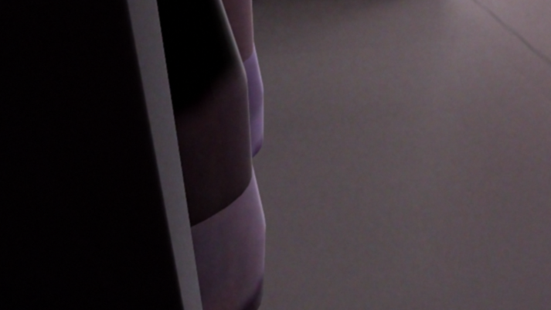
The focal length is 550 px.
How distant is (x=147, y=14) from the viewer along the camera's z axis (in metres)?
0.057

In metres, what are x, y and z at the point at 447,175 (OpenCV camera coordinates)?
(0.194, 0.023, 0.618)

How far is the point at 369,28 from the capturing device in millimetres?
921

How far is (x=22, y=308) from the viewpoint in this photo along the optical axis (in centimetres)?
6.8

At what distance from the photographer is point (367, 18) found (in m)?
0.953

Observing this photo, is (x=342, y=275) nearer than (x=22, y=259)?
No

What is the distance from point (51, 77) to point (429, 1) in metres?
1.048

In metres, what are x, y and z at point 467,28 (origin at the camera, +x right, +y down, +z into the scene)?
(0.320, -0.210, 0.921)

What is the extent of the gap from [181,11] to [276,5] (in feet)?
3.081

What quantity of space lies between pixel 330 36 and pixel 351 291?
0.518m

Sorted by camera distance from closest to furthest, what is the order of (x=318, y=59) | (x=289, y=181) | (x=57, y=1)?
1. (x=57, y=1)
2. (x=289, y=181)
3. (x=318, y=59)

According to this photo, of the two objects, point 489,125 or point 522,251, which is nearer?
point 522,251

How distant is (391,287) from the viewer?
0.491 m

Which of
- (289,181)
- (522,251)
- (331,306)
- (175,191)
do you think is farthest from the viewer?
(289,181)

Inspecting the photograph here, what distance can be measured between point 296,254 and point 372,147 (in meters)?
0.199

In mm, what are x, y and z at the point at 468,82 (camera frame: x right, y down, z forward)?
(275, -103, 782)

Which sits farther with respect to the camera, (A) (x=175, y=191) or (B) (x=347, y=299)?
(B) (x=347, y=299)

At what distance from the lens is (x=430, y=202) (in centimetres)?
58.2

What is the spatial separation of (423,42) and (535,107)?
0.728ft

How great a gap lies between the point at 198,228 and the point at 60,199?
5.6cm

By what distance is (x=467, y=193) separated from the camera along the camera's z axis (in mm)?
593

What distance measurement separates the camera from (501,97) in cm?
74.9

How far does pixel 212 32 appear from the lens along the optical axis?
0.097 m
